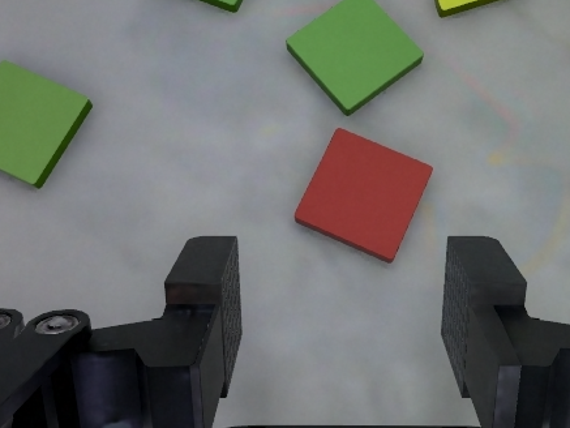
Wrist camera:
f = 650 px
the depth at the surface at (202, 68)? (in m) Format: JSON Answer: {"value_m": 0.172}
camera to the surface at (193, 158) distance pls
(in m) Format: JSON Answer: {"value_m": 0.164}
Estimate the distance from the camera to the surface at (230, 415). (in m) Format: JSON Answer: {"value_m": 0.145}
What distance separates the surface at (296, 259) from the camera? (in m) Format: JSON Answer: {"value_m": 0.155}
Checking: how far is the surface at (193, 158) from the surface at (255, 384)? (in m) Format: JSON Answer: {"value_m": 0.057}
